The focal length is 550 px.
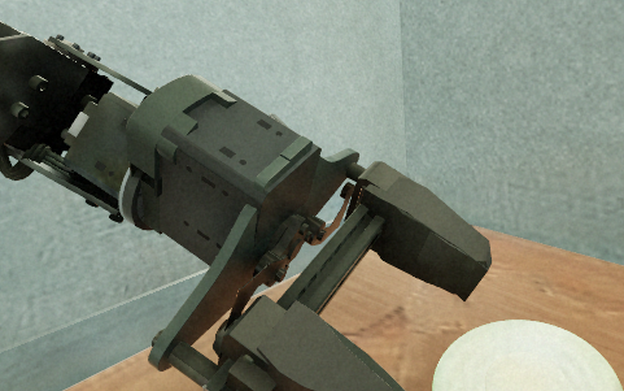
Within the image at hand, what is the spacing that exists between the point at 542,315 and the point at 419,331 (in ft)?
0.180

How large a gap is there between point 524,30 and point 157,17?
22.7cm

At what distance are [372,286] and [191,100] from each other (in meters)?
0.150

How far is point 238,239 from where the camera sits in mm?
149

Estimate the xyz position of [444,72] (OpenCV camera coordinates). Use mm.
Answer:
(81, -76, 330)

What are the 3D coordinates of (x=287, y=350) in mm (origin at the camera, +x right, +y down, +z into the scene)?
(-5, 37, 138)

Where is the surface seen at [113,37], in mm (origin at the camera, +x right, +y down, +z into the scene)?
(-118, -95, 342)

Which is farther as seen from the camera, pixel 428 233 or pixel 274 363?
pixel 428 233

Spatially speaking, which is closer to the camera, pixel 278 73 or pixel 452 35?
pixel 452 35

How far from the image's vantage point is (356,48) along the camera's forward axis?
45.8cm

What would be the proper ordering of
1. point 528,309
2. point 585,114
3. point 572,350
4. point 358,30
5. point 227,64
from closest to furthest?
point 572,350, point 528,309, point 585,114, point 227,64, point 358,30

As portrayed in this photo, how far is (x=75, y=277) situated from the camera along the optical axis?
31.0 centimetres

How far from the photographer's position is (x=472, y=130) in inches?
12.88

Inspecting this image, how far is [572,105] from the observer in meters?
0.275

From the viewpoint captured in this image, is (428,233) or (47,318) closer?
(428,233)

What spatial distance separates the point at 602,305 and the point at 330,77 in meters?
0.271

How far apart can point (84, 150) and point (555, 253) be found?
0.748 feet

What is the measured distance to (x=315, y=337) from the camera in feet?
0.464

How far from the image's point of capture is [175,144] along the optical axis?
0.154 meters

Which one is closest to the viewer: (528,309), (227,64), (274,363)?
(274,363)

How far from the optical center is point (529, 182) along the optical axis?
308mm

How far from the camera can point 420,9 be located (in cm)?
33.0

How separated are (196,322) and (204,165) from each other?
0.136 feet
